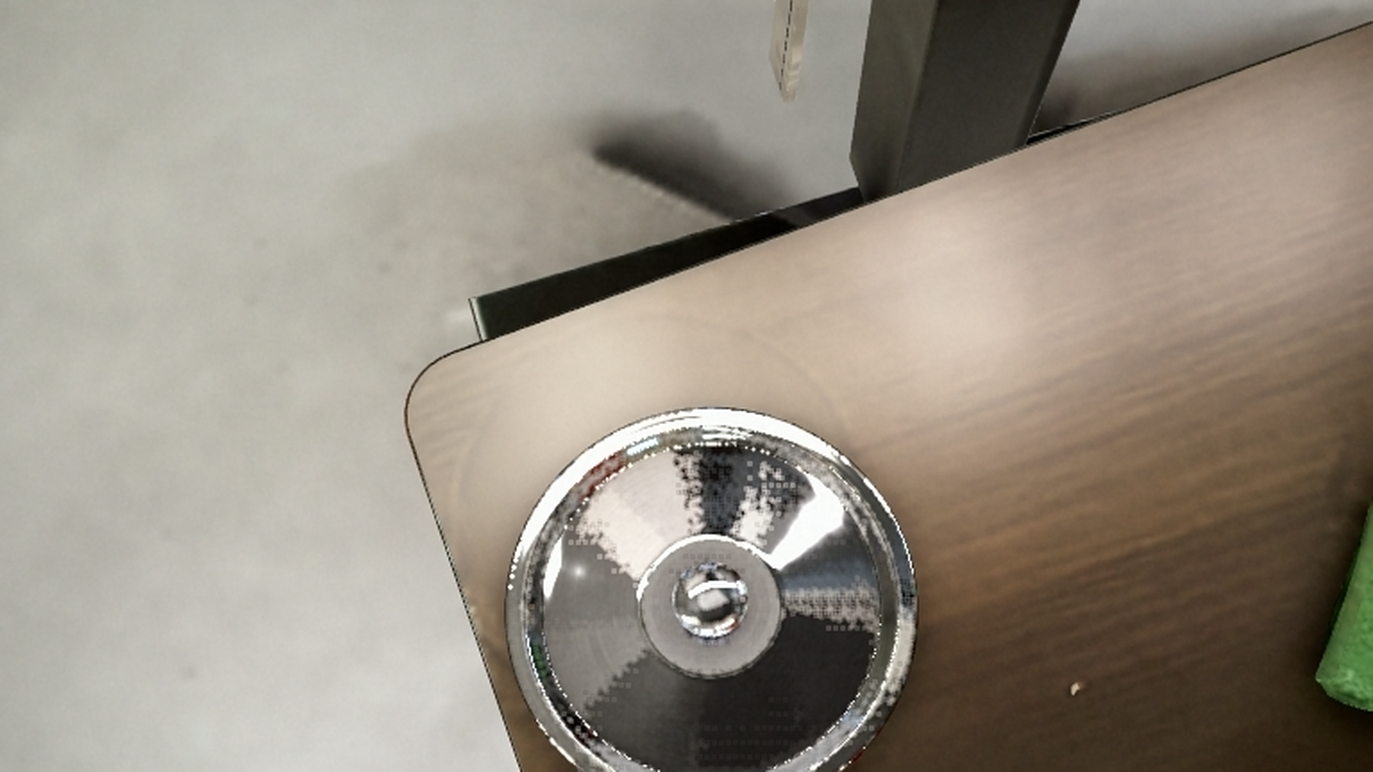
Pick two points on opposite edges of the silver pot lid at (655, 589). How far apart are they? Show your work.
Real size ≈ 9.8 cm
Edge pixels: (506, 589), (917, 589)
Apparent size = 917 - 506 = 411 px
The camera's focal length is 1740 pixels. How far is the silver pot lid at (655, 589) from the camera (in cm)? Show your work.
Distance from the camera = focal length × real size / apparent size = 1740 × 9.8 / 411 = 41.5 cm
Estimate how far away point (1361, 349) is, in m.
0.429
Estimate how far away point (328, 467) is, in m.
1.167
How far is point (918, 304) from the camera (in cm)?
43.5
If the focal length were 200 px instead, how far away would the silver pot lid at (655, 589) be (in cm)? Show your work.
Distance from the camera = focal length × real size / apparent size = 200 × 9.8 / 411 = 4.8 cm
